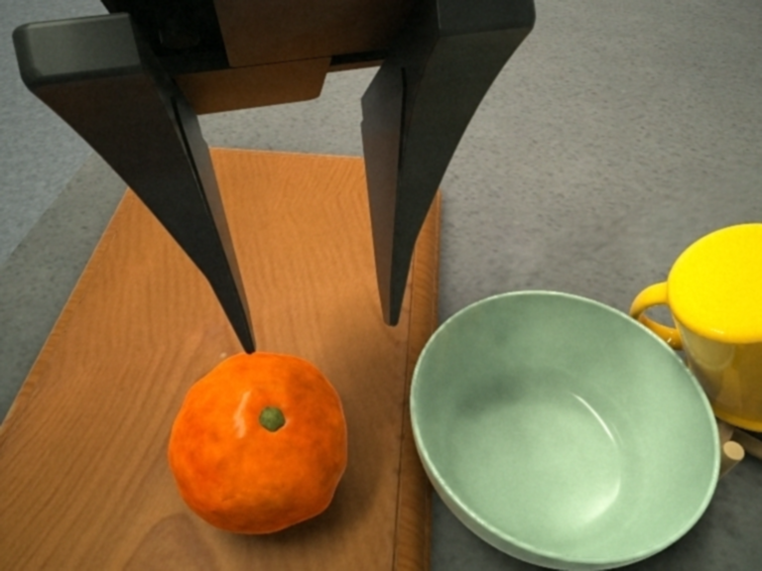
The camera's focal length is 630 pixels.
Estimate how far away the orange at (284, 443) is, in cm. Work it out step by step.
Physical span ≈ 6.9 cm
Opposite edges: (169, 443), (347, 443)
Span in the image = 347 − 169 = 178 px
Depth = focal length × physical span ÷ span in the image = 630 × 6.9 ÷ 178 = 24.4 cm
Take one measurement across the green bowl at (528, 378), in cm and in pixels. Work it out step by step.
Physical span ≈ 13.8 cm
Opposite edges: (449, 318), (673, 542)
Span in the image = √((673 − 449)² + (542 − 318)²) = 317 px
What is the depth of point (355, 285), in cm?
38.0
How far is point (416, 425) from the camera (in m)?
0.275
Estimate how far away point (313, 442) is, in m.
0.238
